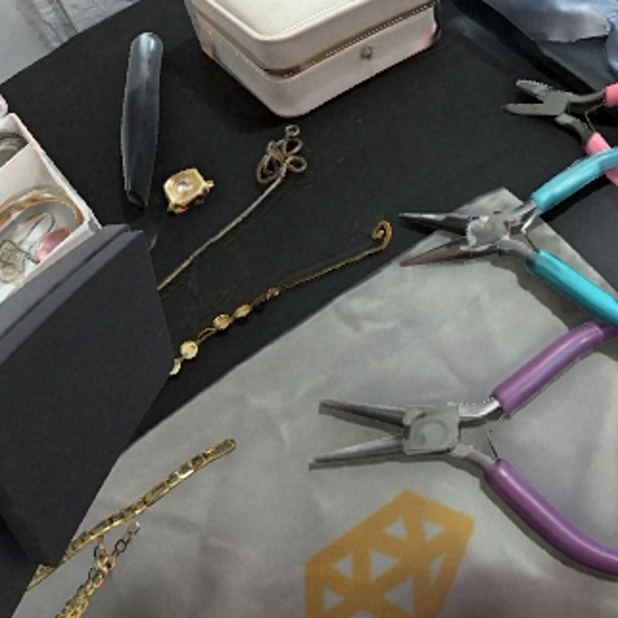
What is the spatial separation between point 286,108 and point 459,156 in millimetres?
79

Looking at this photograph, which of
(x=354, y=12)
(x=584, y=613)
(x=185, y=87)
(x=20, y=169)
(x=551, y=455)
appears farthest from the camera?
(x=185, y=87)

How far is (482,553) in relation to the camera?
149 millimetres

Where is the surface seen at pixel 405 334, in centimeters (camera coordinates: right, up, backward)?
(3.2, -0.9, -18.8)

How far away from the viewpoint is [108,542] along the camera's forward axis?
6.82 inches

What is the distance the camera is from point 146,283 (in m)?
0.080

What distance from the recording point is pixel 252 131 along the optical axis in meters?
0.253

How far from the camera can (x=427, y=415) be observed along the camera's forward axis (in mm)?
166

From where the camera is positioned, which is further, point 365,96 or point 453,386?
point 365,96

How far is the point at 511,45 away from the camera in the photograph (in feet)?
0.830

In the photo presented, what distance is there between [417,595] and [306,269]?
12.0 centimetres

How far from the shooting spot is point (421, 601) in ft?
0.480

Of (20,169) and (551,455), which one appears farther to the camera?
(20,169)

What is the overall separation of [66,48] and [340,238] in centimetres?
26.0

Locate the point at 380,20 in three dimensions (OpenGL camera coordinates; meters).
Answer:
(0.028, 0.129, -0.231)

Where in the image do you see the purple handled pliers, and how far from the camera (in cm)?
(442, 440), 16.1 cm

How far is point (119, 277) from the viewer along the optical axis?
0.072 m

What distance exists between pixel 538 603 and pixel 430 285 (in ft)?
0.363
